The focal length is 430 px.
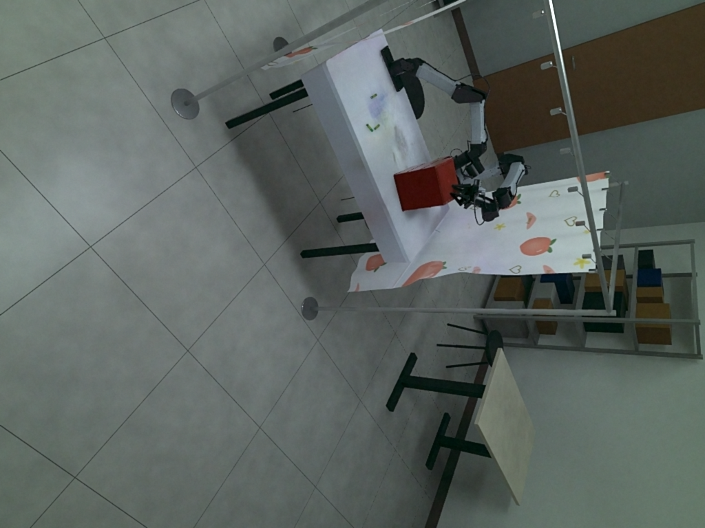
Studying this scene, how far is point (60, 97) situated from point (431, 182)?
58.18 inches

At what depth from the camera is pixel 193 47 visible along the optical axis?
2043 millimetres

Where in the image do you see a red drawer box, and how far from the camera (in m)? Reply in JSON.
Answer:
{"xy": [432, 192], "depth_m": 1.894}

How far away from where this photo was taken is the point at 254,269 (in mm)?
2254

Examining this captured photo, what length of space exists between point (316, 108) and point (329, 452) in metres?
1.973

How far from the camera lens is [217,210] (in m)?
2.097

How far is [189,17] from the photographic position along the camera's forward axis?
2037 millimetres

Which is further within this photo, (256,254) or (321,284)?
(321,284)

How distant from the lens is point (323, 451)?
8.479 ft

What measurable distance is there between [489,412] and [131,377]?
208.2 centimetres

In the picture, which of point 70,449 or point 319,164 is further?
point 319,164

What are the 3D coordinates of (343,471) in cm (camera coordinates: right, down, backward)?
(-5.4, 131.2, -271.4)

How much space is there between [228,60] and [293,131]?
50.9 centimetres

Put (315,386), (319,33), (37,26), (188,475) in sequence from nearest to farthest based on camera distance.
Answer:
(319,33)
(37,26)
(188,475)
(315,386)

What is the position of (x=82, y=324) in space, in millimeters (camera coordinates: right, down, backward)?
(-1012, 228, -1614)

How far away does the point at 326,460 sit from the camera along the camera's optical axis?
8.525 ft

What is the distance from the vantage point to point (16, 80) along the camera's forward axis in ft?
4.907

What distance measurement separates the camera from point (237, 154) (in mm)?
2211
